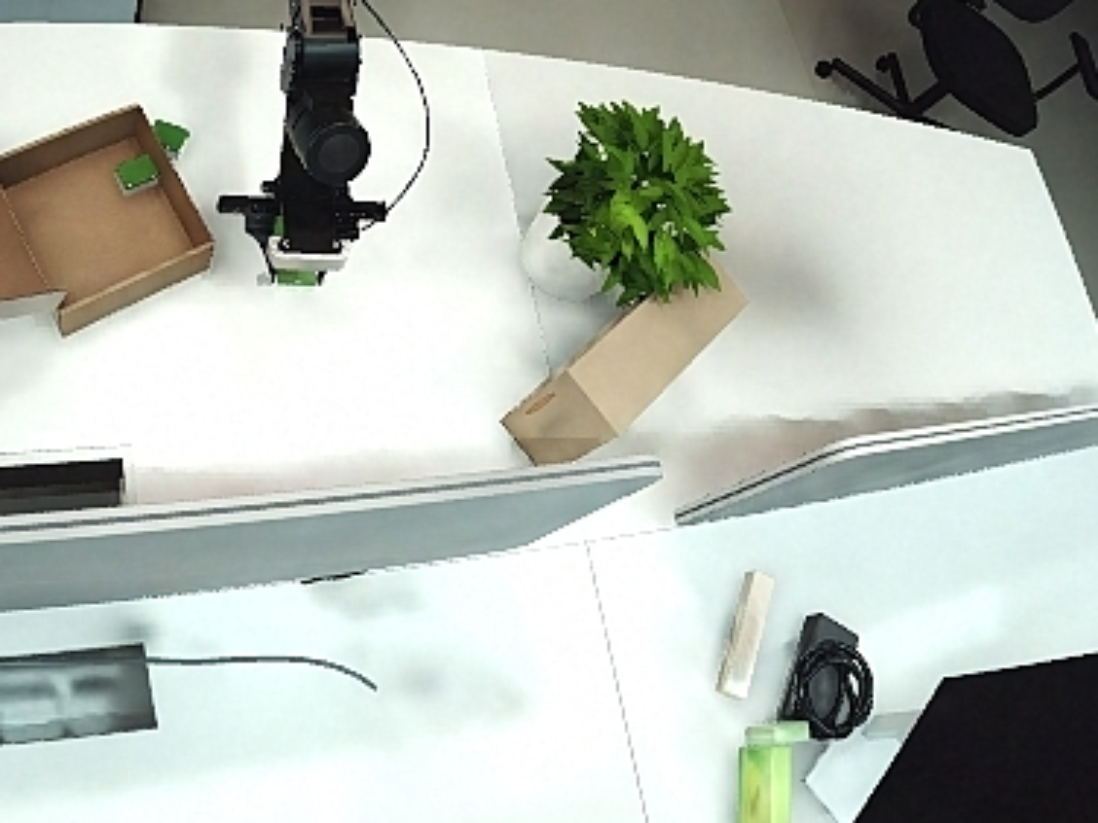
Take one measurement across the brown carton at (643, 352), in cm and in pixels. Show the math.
Physical span ≈ 31.5 cm
Opposite edges: (528, 455), (728, 277)
Span in the image = √((728 − 528)² + (455 − 277)²) = 268 px
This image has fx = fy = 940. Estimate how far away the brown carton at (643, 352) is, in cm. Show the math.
Distance from the camera = focal length × physical span / span in the image = 940 × 31.5 / 268 = 110.5 cm
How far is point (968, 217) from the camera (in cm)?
173.3
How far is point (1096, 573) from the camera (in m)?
1.57
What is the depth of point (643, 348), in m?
1.01
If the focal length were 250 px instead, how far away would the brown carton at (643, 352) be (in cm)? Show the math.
Distance from the camera = focal length × physical span / span in the image = 250 × 31.5 / 268 = 29.4 cm
